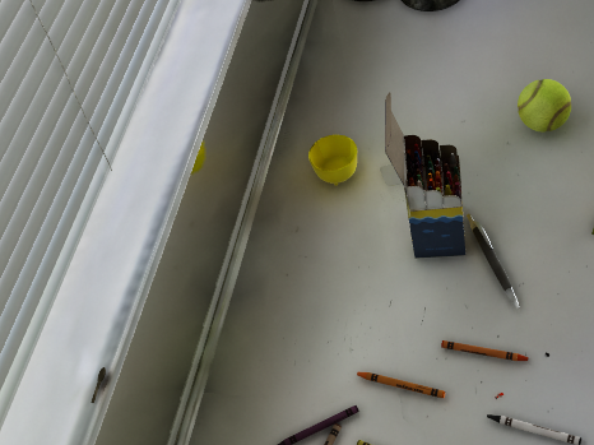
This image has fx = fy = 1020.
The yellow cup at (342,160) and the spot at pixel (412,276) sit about 0.6 ft from each other.
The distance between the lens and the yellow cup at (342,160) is 4.0 ft.
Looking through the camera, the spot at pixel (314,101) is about 4.3 ft away.
